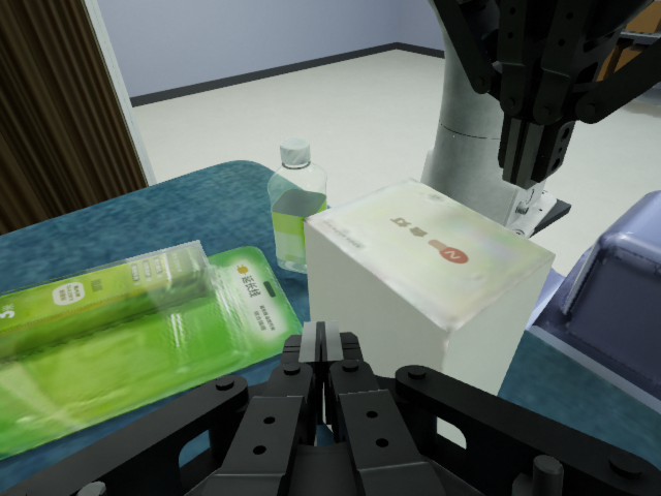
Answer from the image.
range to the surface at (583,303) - 21.7 inches
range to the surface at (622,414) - 13.2 inches
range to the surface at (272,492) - 2.4 inches
